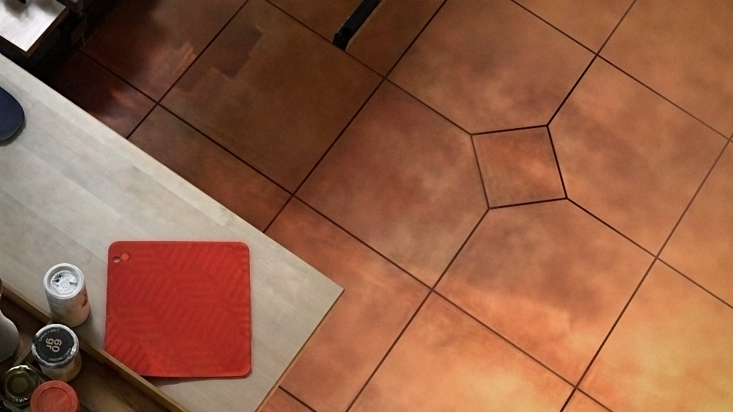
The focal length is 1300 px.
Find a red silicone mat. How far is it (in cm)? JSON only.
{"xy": [183, 329], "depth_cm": 170.4}
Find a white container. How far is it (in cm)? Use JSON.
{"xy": [64, 301], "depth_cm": 159.2}
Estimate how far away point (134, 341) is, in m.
1.687
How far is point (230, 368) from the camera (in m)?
1.692
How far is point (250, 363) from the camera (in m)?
1.698
